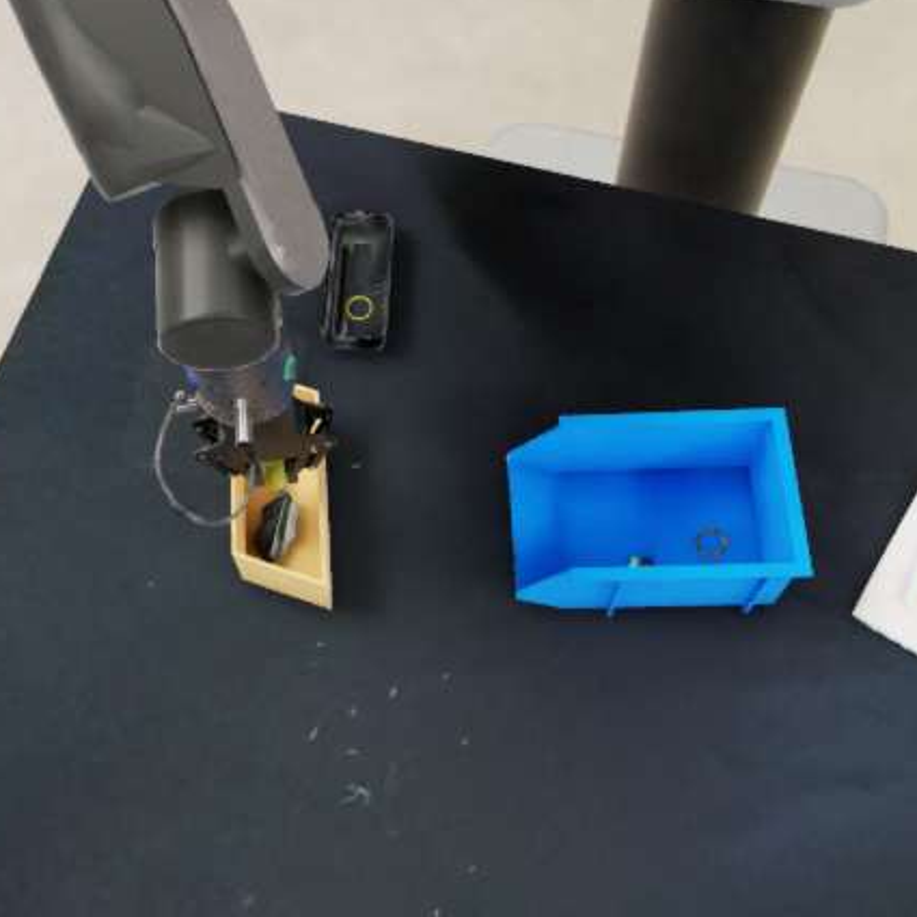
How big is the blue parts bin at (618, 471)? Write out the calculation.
Physical size ~ 18.2 cm
Edge pixels: (511, 519), (800, 508)
Apparent size = sqrt((800 - 511)**2 + (519 - 508)**2) = 289 px
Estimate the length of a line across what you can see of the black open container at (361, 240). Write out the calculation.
Physical size ~ 4.9 cm
Edge pixels: (326, 278), (390, 283)
Apparent size = sqrt((390 - 326)**2 + (283 - 278)**2) = 64 px
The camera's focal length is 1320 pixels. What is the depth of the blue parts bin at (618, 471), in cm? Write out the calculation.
Depth = focal length * physical size / apparent size = 1320 * 18.2 / 289 = 83.1 cm
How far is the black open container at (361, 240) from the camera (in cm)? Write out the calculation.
Depth = focal length * physical size / apparent size = 1320 * 4.9 / 64 = 101.1 cm
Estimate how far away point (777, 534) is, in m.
0.844
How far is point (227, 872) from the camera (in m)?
0.837
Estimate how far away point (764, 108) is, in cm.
99.5
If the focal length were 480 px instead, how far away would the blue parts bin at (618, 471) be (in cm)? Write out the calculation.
Depth = focal length * physical size / apparent size = 480 * 18.2 / 289 = 30.2 cm
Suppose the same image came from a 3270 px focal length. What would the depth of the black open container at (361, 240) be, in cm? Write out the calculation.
Depth = focal length * physical size / apparent size = 3270 * 4.9 / 64 = 250.4 cm
